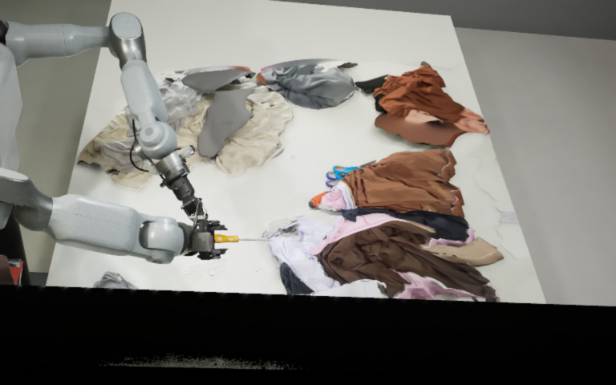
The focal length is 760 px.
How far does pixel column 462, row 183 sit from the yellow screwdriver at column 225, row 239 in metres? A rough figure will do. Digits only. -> 1.0
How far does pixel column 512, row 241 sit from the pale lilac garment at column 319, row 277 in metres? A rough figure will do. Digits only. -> 0.7
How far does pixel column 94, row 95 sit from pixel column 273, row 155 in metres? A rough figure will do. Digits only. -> 0.7
